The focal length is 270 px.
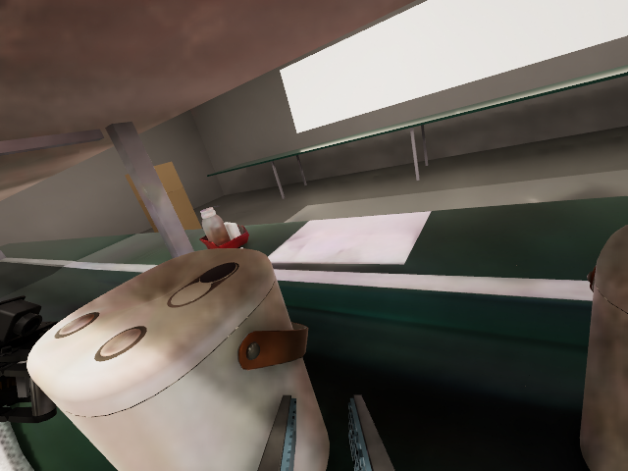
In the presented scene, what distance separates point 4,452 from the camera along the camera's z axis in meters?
0.34

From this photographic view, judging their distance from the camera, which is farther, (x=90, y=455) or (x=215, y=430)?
(x=90, y=455)

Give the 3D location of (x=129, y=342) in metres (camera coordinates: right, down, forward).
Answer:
(-0.075, 0.044, 0.108)

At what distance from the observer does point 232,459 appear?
0.12m

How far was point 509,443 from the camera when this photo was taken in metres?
0.23

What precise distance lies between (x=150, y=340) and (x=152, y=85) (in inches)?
18.44

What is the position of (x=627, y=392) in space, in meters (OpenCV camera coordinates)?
(0.174, 0.087, 0.148)

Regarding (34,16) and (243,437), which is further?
(34,16)

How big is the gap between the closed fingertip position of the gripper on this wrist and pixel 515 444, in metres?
0.20

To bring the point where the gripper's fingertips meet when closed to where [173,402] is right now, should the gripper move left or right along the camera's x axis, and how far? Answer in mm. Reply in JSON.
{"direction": "left", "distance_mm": 59}

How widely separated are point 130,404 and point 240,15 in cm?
35.3

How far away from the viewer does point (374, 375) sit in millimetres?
317

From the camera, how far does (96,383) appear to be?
94mm

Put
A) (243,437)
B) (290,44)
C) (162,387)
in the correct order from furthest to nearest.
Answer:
(290,44) → (243,437) → (162,387)

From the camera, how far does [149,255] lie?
102.7 centimetres

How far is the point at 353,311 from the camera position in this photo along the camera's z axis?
43.0cm

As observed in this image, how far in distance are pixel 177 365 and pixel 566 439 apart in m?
0.31

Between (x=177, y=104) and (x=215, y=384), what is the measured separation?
0.65m

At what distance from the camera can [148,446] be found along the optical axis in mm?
104

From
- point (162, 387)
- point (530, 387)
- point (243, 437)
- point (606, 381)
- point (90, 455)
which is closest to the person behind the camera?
point (162, 387)

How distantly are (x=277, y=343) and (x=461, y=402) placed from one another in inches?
9.13

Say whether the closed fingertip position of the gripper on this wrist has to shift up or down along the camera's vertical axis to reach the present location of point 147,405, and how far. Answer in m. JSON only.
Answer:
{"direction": "up", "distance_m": 0.038}

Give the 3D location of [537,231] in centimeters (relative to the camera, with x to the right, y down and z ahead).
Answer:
(40.3, -0.8, 48.1)

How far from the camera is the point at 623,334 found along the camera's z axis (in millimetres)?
140

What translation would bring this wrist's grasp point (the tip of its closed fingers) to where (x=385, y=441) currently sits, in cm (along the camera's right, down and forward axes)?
(6.3, 9.3, 10.5)

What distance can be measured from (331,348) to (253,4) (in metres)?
0.42

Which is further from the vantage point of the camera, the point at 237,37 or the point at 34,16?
the point at 237,37
